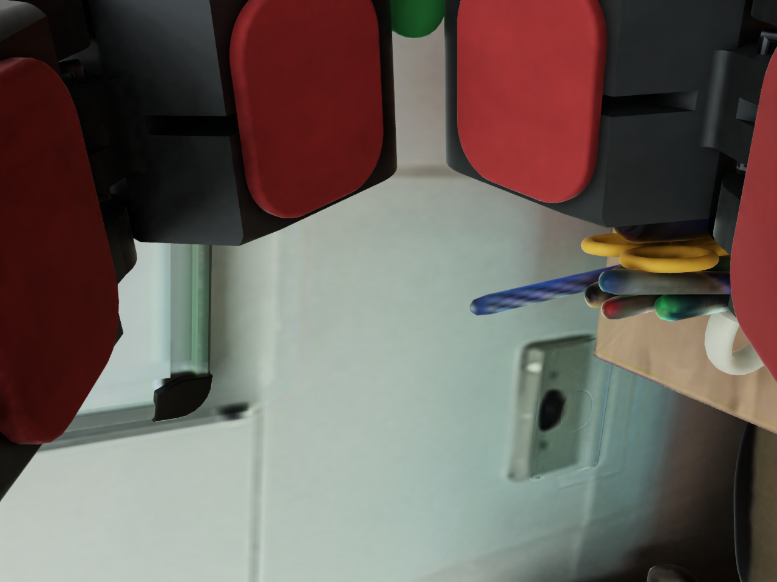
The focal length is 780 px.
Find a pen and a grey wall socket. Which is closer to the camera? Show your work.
Pen: pixel (711, 279), depth ≈ 28.7 cm
Grey wall socket: pixel (581, 377), depth ≈ 62.8 cm
Compare the depths: 28.7 < 62.8
Closer: pen
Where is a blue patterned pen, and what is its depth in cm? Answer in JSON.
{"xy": [561, 289], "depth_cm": 30.0}
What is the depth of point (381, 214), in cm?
50.0
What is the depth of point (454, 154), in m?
0.14
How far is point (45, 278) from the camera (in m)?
0.07
